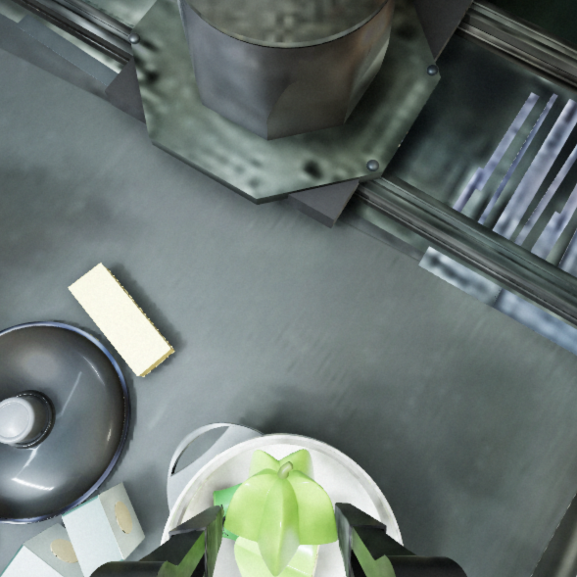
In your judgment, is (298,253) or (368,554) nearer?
(368,554)

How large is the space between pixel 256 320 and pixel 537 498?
0.682 feet

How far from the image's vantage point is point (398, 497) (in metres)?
0.26

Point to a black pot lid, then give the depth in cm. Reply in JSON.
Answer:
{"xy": [28, 458], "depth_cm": 24.0}

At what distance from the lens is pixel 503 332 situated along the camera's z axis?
0.28 meters

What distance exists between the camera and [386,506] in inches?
7.81

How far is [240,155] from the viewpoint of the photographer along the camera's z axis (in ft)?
0.90

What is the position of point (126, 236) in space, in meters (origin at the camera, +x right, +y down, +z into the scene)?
(-0.115, -0.037, 0.293)

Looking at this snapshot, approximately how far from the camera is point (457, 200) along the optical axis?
309mm

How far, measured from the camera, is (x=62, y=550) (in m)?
0.22

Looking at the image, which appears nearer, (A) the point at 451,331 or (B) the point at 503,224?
(A) the point at 451,331

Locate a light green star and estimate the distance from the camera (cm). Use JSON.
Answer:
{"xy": [302, 509], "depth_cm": 16.8}

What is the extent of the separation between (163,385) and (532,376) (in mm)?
244

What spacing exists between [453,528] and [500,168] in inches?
9.91

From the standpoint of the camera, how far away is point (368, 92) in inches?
11.38

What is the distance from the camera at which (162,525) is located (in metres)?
0.25

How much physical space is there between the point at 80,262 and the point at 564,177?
0.36 meters

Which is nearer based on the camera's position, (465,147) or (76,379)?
(76,379)

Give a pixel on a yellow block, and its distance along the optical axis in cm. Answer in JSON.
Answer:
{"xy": [132, 339], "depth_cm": 26.1}

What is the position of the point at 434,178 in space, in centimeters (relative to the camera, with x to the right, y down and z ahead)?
(10.8, -8.1, 31.4)
